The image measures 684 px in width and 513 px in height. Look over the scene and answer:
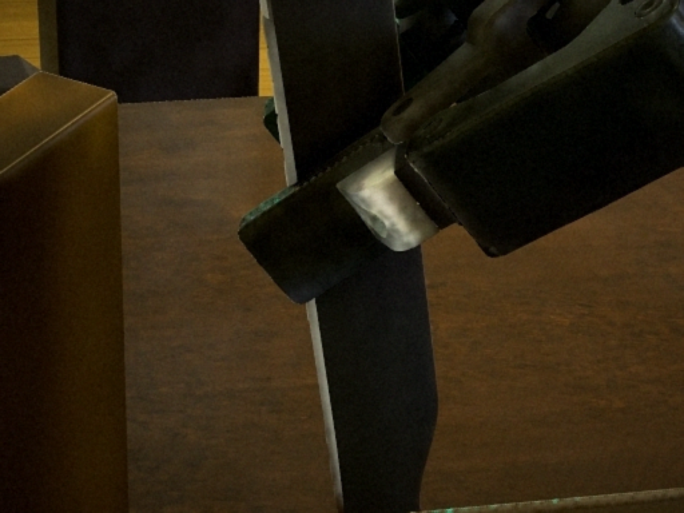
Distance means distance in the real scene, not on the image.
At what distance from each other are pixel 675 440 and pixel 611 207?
0.445 ft

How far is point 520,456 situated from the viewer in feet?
1.762

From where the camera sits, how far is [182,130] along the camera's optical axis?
0.706 metres

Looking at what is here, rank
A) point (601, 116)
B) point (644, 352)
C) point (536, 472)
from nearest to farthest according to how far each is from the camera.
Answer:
point (601, 116)
point (536, 472)
point (644, 352)

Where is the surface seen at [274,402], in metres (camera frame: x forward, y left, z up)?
(0.556, 0.019, -0.041)

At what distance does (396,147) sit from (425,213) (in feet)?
0.052

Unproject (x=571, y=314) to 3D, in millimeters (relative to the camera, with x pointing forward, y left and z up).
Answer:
(603, -70, -18)

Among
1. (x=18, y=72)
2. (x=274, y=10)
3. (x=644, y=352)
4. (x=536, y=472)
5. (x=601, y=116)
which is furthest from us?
(x=18, y=72)

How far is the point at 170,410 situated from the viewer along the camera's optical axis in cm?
55.1

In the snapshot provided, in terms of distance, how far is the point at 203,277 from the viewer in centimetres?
61.6

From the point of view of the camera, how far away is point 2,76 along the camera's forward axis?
7.111 feet

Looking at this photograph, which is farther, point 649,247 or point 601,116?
point 649,247

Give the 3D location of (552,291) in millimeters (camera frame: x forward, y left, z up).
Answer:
(614, -65, -11)

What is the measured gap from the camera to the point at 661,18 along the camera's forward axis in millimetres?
338

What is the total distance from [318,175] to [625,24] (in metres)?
0.077

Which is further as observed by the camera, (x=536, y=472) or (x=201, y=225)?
(x=201, y=225)

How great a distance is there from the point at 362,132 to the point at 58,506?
191mm

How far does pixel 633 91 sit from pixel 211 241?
12.04 inches

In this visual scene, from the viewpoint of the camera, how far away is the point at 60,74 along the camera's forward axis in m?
0.969

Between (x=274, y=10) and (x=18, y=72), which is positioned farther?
(x=18, y=72)

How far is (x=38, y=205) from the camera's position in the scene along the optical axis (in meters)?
0.198

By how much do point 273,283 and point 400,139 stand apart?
0.235 m

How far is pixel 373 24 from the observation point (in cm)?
39.0
